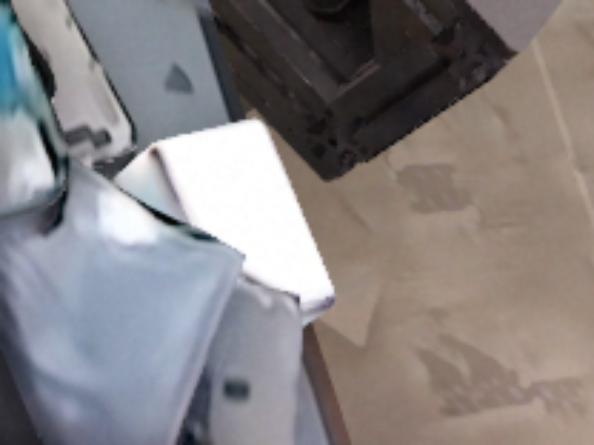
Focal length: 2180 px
<question>Depth reading at the point at (115, 280)?</question>
<answer>21.3in</answer>
<question>Range to the point at (298, 221)?</question>
<answer>22.9in</answer>
<question>Does the point at (267, 372) sit beyond the 9.4in mark from the camera?</question>
<answer>yes</answer>
<question>Need depth of the point at (295, 138) from the camera.</question>
<answer>51.0in</answer>
